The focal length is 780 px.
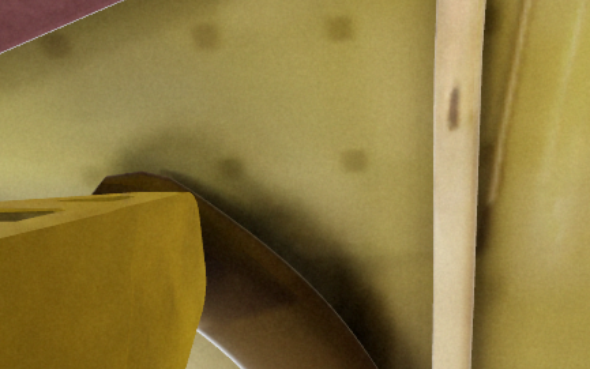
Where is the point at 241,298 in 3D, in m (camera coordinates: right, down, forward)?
(-0.008, 0.018, 0.129)

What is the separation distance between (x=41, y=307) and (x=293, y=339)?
3.00 inches

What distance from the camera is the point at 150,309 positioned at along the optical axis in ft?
0.268

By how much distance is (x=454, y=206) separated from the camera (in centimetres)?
11.8

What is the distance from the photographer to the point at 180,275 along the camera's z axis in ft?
0.295

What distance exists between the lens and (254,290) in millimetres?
129

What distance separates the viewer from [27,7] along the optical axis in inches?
4.23

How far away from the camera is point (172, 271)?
0.287 ft

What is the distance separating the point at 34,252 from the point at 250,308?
0.240ft

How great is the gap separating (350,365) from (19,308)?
0.286 feet

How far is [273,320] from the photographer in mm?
131

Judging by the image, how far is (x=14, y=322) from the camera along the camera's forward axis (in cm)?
5.7

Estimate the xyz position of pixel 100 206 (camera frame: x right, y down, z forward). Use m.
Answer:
(-0.017, 0.002, 0.075)

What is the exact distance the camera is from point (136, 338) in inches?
3.07

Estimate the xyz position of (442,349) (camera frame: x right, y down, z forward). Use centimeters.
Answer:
(2.5, 2.8, 13.3)
